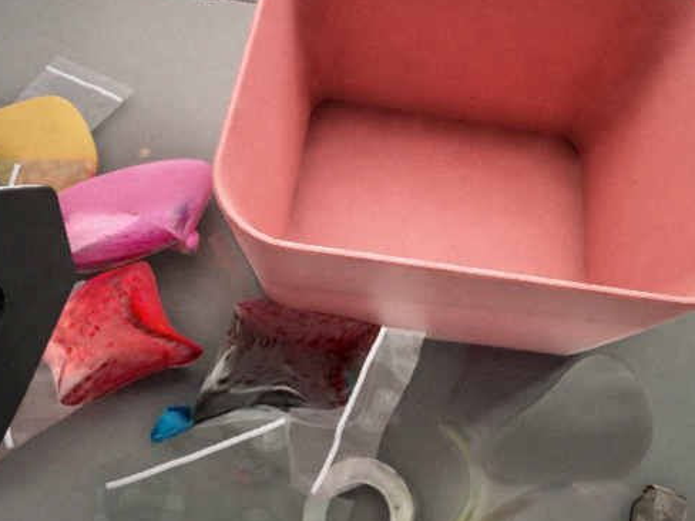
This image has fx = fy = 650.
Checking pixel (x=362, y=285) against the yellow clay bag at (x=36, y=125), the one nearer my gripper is pixel (x=362, y=285).
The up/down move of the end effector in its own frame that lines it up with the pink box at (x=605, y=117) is 59 mm down.
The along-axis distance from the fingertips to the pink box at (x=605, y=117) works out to 227 mm.
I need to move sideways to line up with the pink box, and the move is 96 mm right.
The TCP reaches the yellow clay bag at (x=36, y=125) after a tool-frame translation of 172 mm left, 57 mm down and 208 mm forward.
